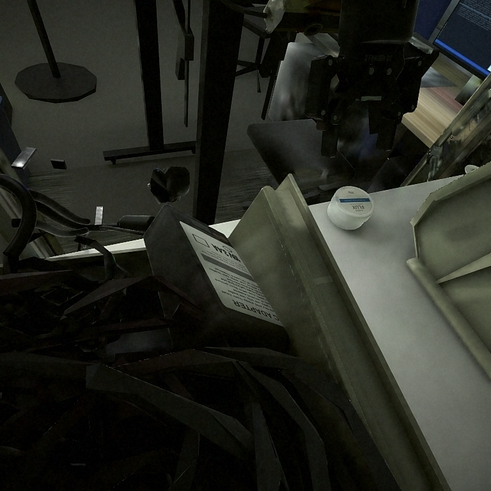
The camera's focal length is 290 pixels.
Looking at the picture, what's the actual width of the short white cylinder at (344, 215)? 2.5 inches
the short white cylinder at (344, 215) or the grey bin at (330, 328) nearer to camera the grey bin
